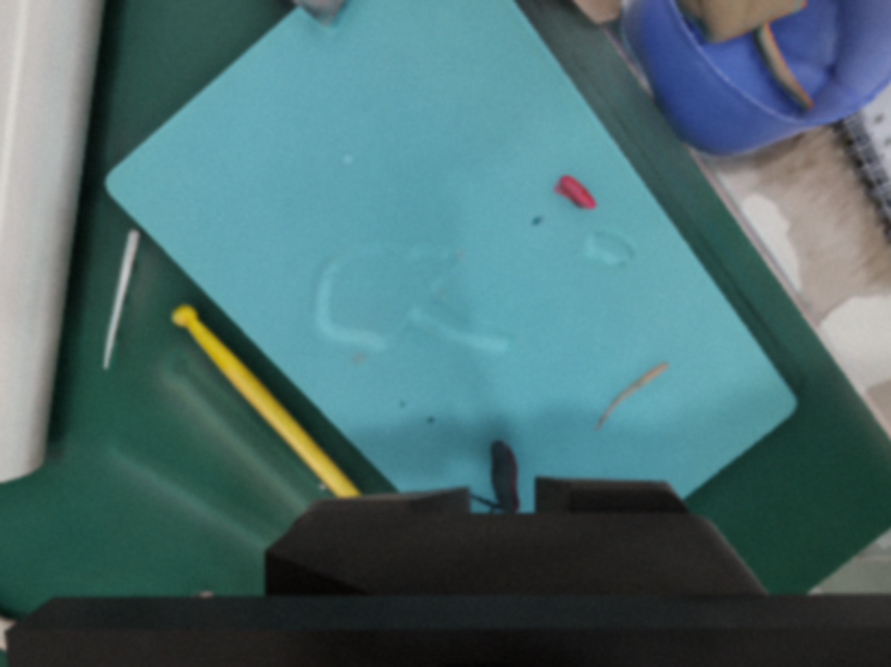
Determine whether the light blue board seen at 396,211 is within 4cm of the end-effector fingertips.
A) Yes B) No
B) No
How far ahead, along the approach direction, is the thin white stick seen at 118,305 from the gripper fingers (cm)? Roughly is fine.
1cm
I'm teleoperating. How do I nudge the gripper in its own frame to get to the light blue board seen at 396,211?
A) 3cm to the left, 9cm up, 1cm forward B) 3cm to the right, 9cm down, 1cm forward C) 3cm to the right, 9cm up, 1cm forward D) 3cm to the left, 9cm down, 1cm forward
A) 3cm to the left, 9cm up, 1cm forward
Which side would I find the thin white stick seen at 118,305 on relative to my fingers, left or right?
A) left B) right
A) left
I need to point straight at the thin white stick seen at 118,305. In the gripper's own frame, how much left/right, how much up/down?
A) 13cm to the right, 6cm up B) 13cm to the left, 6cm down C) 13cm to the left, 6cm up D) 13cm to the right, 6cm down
C) 13cm to the left, 6cm up
